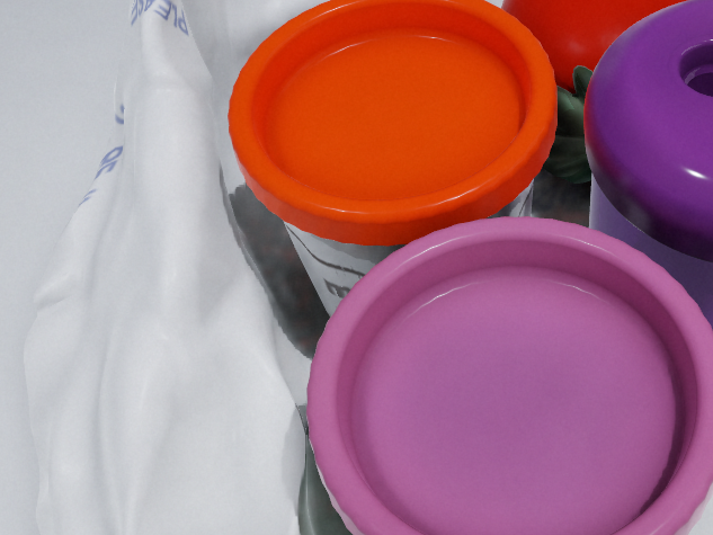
sensor-to-point at [676, 126] distance: 13 cm
distance from camera to the point at [140, 413]: 15 cm
camera depth of the point at [145, 518]: 14 cm
spatial distance the point at [676, 126] to the point at [433, 381]: 5 cm
depth reading for the point at [250, 421]: 16 cm
nearest to cam (the point at [452, 124]|the point at [380, 379]): the point at [380, 379]
